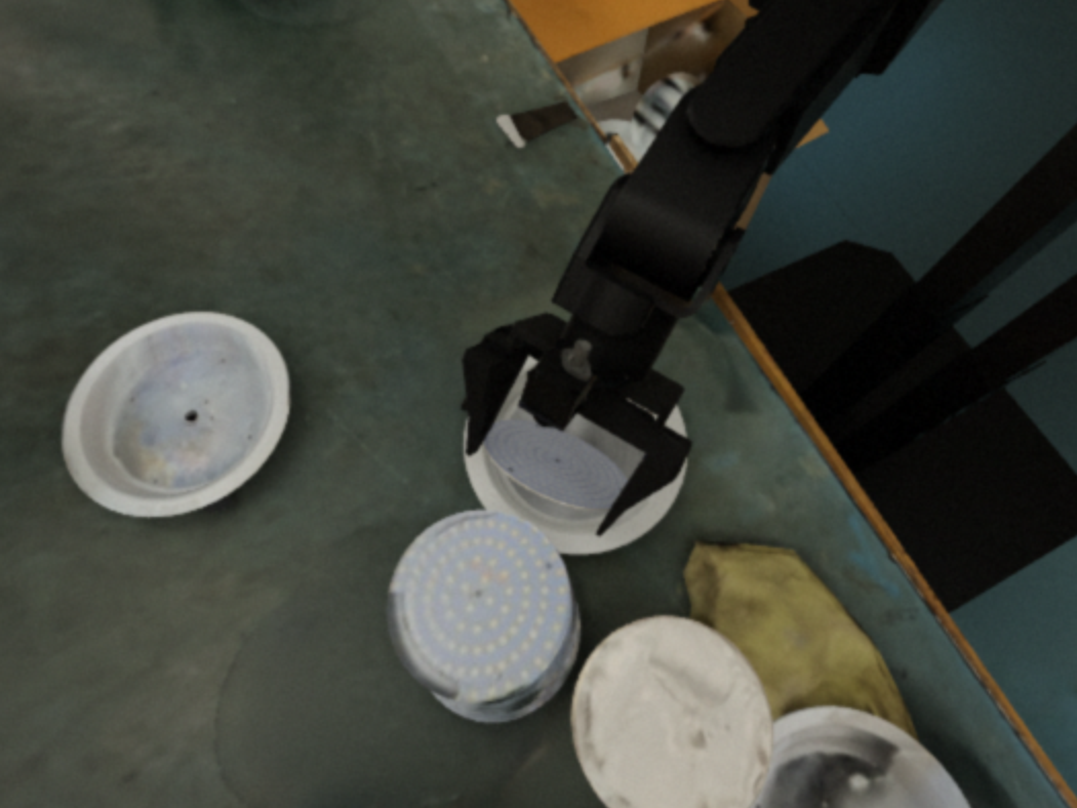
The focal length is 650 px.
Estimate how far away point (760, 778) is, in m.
0.345
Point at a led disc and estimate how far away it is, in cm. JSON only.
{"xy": [472, 577], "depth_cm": 39.3}
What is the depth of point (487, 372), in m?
0.376
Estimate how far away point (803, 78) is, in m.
0.336
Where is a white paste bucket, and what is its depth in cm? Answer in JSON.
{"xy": [682, 731], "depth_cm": 34.7}
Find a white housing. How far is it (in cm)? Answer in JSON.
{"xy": [185, 443], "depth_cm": 50.0}
